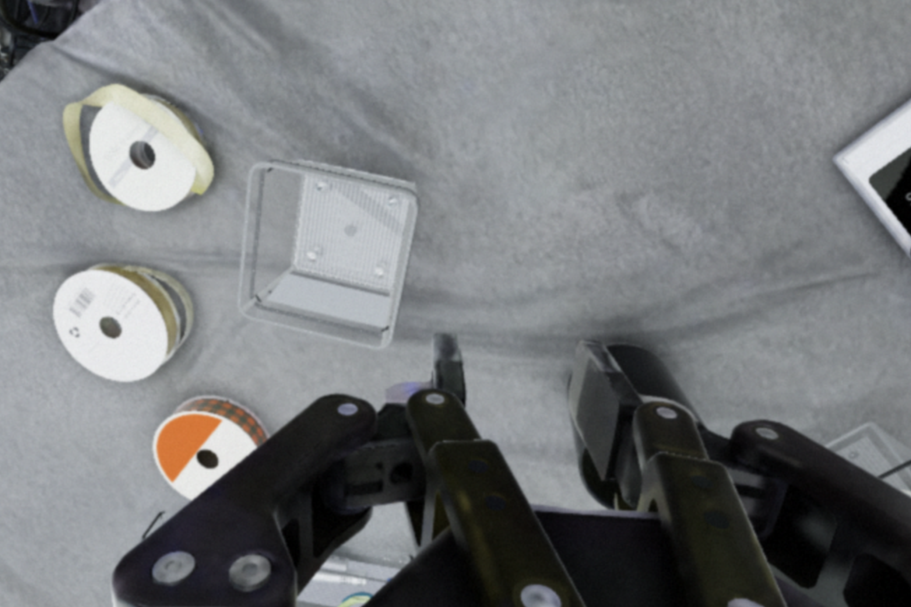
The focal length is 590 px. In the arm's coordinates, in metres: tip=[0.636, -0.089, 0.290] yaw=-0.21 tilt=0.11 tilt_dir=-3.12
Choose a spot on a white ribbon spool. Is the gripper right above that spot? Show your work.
White ribbon spool: at (189, 158)
Going straight down, the gripper lands at: (504, 196)
Error right in the image ≈ -0.226 m
Error up in the image ≈ 0.012 m
Image right, in the arm's axes = (cos(yaw), sin(yaw)) = (cos(-0.21), sin(-0.21)) = (0.978, -0.208)
Image up, in the arm's axes = (-sin(yaw), cos(yaw)) = (0.208, 0.978)
Move = error right × image right + error up × image up = -0.226 × (0.978, -0.208) + 0.012 × (0.208, 0.978) = (-0.219, 0.059) m
New position = tip + move = (0.636, -0.089) + (-0.219, 0.059) = (0.417, -0.030) m
Distance to move = √((-0.219)² + 0.059²) = 0.227 m
Lined up (within 0.02 m)? 0.227 ≥ 0.02, so no
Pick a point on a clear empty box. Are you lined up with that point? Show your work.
Clear empty box: at (303, 242)
Going straight down, the gripper lands at: (504, 196)
Error right in the image ≈ -0.140 m
Error up in the image ≈ -0.041 m
Image right, in the arm's axes = (cos(yaw), sin(yaw)) = (cos(-0.21), sin(-0.21)) = (0.978, -0.208)
Image up, in the arm's axes = (-sin(yaw), cos(yaw)) = (0.208, 0.978)
Move = error right × image right + error up × image up = -0.140 × (0.978, -0.208) + (-0.041) × (0.208, 0.978) = (-0.145, -0.011) m
New position = tip + move = (0.636, -0.089) + (-0.145, -0.011) = (0.491, -0.100) m
Distance to move = √((-0.145)² + (-0.011)²) = 0.145 m
Lined up (within 0.02 m)? 0.145 ≥ 0.02, so no
